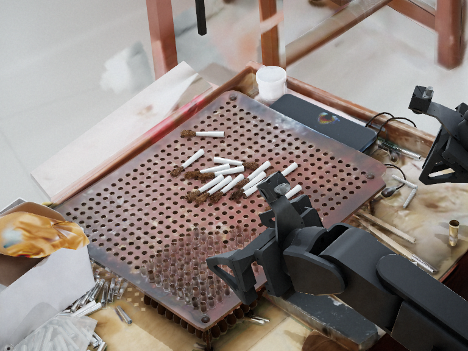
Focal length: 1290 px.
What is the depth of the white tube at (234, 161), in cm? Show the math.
Actual span ≈ 6.5 cm
Opposite edges: (213, 158), (258, 166)
Span in the image = √((258 − 213)² + (166 − 158)²) = 46 px
Depth = focal length × actual span ÷ span in the image = 1290 × 6.5 ÷ 46 = 182.3 cm
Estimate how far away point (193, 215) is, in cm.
176.2
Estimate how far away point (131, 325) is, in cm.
168.4
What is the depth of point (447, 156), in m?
1.662
